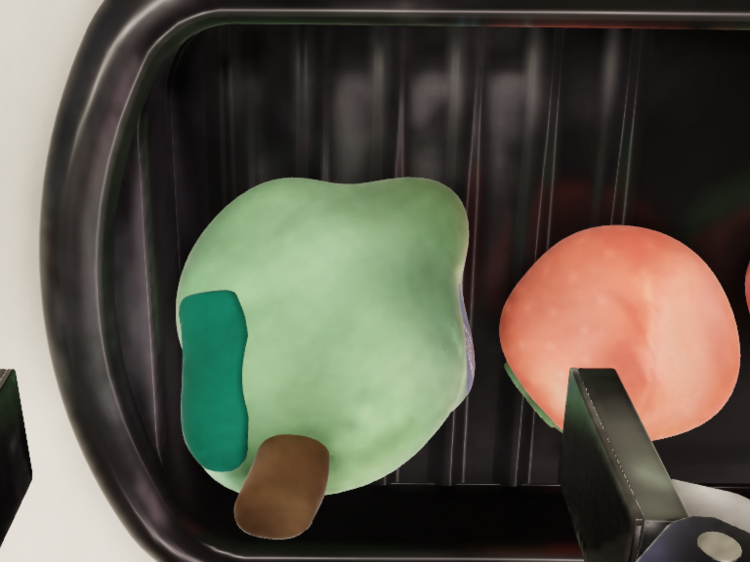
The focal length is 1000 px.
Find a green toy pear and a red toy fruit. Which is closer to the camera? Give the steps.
Green toy pear: at (359, 386), depth ≈ 16.7 cm
Red toy fruit: at (647, 293), depth ≈ 21.0 cm
Depths: 16.7 < 21.0
Closer to the camera: green toy pear
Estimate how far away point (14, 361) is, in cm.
25.6
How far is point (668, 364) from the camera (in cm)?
21.1
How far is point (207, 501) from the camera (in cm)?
25.1
